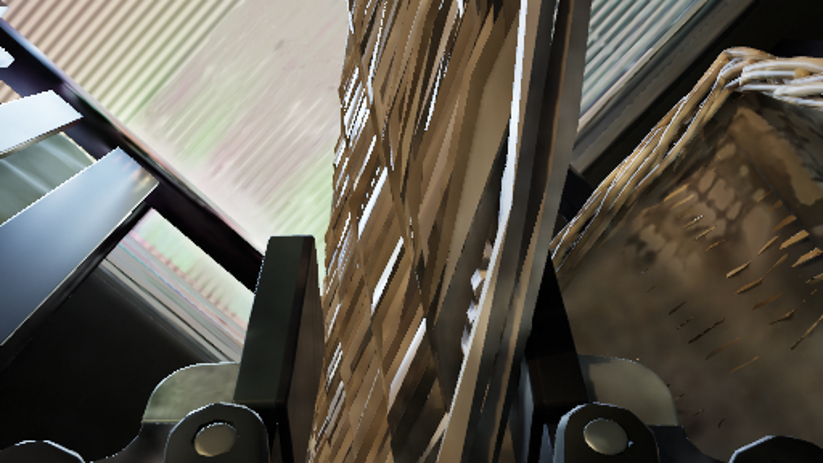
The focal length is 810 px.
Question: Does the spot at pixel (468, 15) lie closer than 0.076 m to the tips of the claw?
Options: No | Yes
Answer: Yes

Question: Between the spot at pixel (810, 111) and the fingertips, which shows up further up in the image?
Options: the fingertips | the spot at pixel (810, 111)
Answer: the spot at pixel (810, 111)

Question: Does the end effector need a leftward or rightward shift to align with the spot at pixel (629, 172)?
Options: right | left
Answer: right

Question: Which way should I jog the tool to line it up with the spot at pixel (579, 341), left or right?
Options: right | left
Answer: right

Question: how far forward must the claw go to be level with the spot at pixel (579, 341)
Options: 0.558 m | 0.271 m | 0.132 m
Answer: 0.271 m

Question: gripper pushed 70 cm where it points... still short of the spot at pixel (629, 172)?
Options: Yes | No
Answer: No

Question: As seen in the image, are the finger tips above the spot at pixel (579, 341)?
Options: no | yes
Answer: yes

